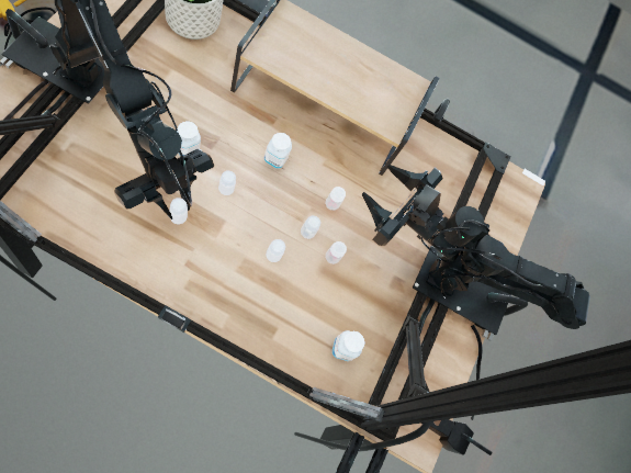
How far from the camera would you say the wooden shelf seen at (395, 92) is?
132 cm
How far from the camera would you say the green plant seen at (195, 15) is?
134 cm
How far from the camera would you say the white medicine bottle seen at (274, 161) is?
133 cm
How far from the camera would you say the surface at (487, 303) is?
133 cm
How far from the camera would you say the surface at (566, 301) is?
116 cm
